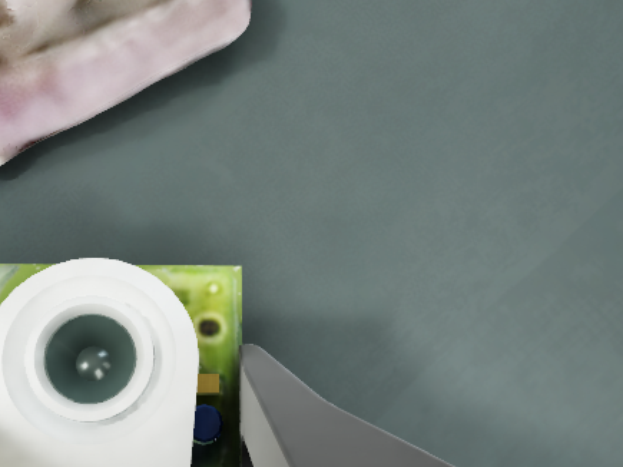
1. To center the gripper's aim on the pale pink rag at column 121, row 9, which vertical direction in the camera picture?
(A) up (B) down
(A) up
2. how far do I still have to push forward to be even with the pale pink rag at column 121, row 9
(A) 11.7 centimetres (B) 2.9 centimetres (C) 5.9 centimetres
(C) 5.9 centimetres
